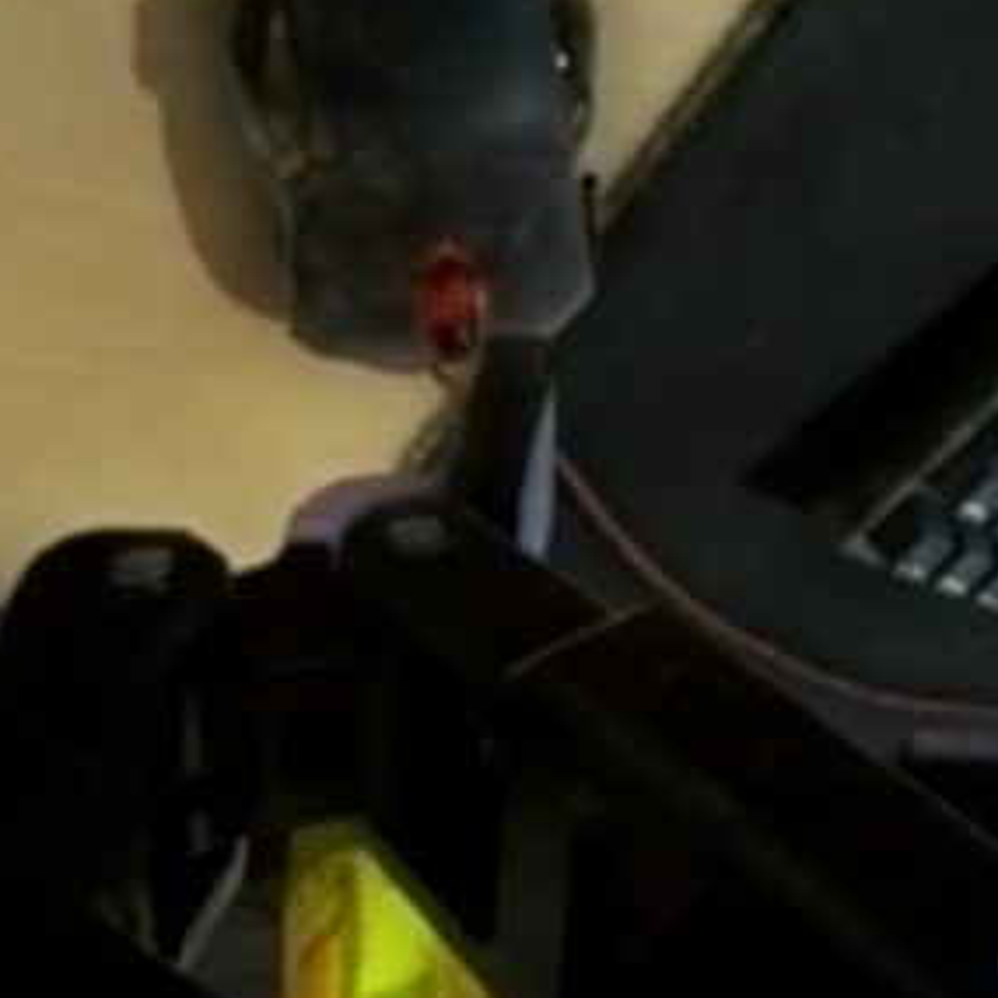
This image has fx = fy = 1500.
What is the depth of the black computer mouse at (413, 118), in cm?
27.5
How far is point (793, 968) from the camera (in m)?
0.076
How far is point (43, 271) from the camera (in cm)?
30.6
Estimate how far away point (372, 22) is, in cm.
25.4
